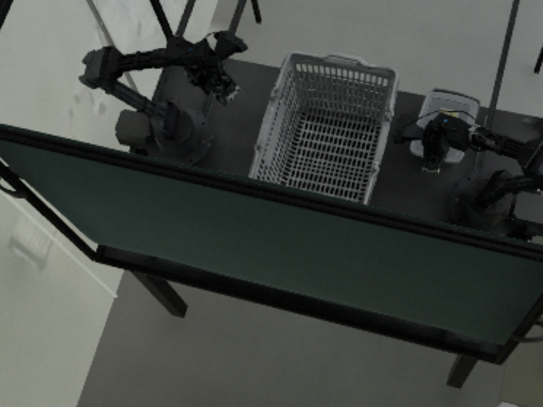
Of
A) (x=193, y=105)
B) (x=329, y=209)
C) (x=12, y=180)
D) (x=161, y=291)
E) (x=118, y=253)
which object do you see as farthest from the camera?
(x=161, y=291)

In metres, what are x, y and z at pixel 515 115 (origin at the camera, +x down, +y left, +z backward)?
(-0.260, -0.729, -2.411)

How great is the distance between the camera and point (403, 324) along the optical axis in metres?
2.21

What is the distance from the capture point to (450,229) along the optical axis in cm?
136.8

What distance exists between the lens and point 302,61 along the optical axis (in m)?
2.29

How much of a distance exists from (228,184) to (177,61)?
678 mm

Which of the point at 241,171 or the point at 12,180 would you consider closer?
the point at 12,180

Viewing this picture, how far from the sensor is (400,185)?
2.37 meters

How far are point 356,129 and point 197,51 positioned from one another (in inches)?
26.18

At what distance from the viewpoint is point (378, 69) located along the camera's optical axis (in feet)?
7.37

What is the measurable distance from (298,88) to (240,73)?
0.27 m

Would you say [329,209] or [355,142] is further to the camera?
[355,142]

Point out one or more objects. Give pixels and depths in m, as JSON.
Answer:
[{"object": "grey shopping basket", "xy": [391, 75], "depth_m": 2.234}]

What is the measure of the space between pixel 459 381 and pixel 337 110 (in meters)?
1.03

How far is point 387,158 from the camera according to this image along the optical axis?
2410 millimetres

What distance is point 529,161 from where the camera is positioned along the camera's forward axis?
1869 millimetres

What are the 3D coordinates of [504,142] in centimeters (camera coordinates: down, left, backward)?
(-14.6, -55.6, -192.7)

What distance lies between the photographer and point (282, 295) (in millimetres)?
2287
